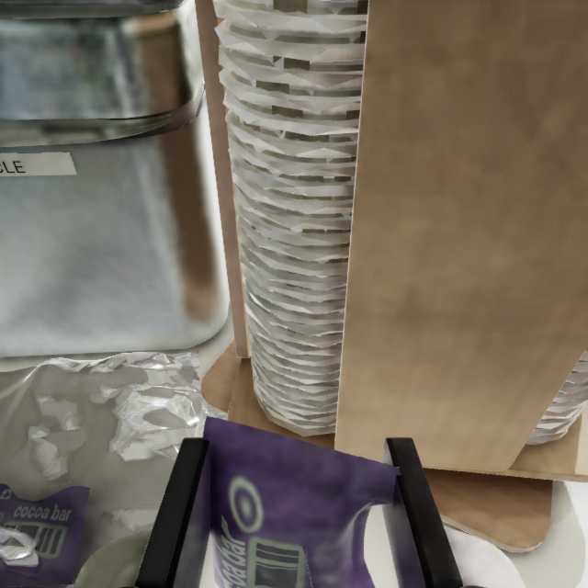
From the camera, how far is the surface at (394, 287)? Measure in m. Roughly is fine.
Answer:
0.15 metres.
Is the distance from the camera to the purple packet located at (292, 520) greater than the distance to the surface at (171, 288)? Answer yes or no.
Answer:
No
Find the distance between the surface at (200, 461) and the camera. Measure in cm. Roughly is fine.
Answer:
The depth is 10 centimetres.
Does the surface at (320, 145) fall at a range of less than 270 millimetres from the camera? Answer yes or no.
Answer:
Yes
